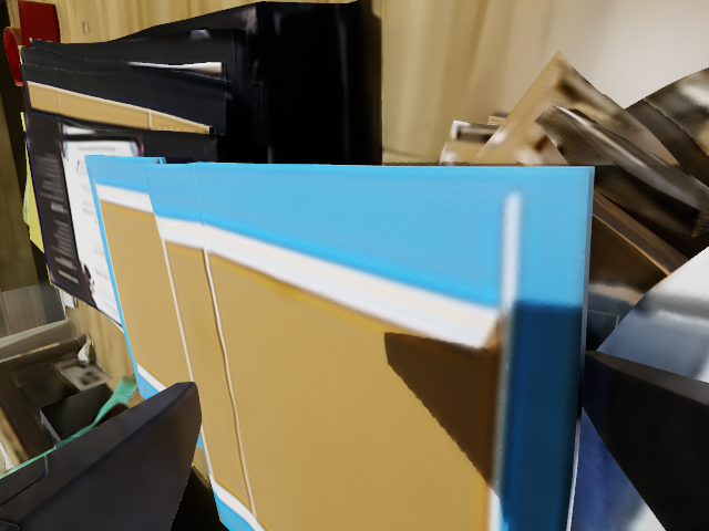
The distance from the camera to the surface at (522,326) comes out to 0.101m.
In camera coordinates, the surface at (511,453) has a depth of 0.113m.
The surface at (522,326) and the surface at (438,481) are 0.064m apart.
The surface at (438,481) is at a depth of 0.138m.
Given the surface at (647,273) and the surface at (39,160), the farther one from the lens is the surface at (39,160).
The surface at (392,346) sits 0.137m from the camera.
